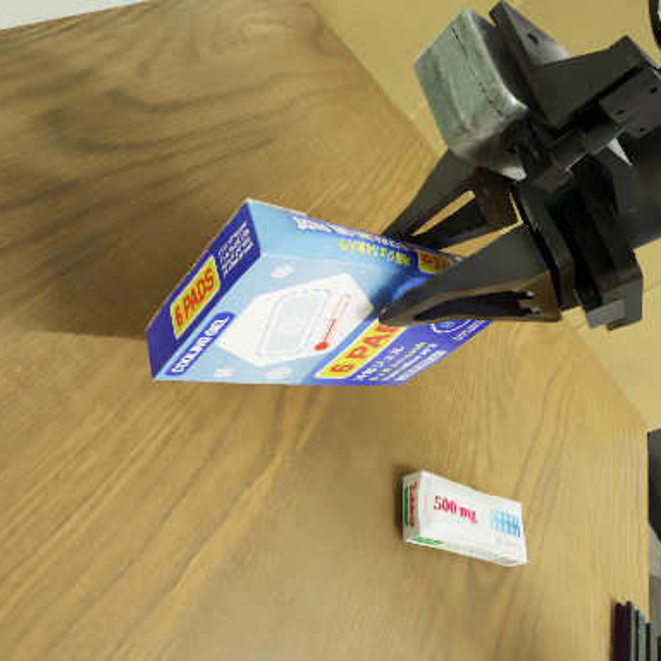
- the white box @ (457, 524) distance to camera: 43.5 cm
- the white box @ (457, 524) physical width: 5.1 cm
